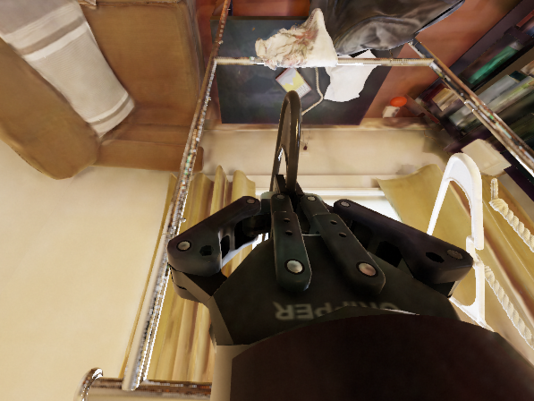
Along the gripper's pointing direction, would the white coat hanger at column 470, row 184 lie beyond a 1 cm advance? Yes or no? yes
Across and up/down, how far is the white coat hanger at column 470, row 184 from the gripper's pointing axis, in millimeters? You'd move 191 mm to the right and 14 mm down.
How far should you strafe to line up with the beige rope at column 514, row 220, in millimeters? That's 379 mm to the right.
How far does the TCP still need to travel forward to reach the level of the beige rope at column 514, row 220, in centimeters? Roughly 11.4 cm.
